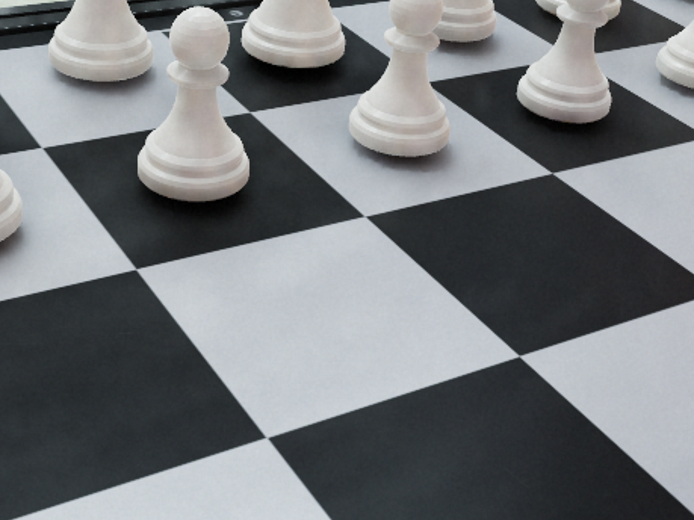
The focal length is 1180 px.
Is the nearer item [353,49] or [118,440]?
[118,440]

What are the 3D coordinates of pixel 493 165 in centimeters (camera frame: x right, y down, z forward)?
(2.3, -1.5, 18.8)

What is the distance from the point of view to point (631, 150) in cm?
19.8

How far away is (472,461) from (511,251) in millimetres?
45

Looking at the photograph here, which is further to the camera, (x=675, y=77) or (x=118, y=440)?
(x=675, y=77)

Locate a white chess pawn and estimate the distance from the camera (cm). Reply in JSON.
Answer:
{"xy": [198, 165], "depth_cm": 16.4}

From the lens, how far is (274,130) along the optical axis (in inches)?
7.47

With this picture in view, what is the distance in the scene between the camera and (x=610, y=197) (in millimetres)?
183

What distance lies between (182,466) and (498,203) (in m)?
0.074

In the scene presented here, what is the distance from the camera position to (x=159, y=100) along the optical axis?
194 mm

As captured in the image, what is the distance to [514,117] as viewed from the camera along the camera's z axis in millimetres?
204

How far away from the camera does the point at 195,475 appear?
0.402ft

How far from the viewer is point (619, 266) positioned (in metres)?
0.166

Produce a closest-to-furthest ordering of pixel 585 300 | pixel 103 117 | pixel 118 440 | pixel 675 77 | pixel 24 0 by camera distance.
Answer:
1. pixel 118 440
2. pixel 585 300
3. pixel 103 117
4. pixel 675 77
5. pixel 24 0

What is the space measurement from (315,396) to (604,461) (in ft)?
0.108

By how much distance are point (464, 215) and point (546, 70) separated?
4.1 cm

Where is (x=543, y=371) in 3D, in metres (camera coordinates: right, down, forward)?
(0.024, 0.013, 0.144)

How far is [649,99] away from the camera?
21.6 centimetres
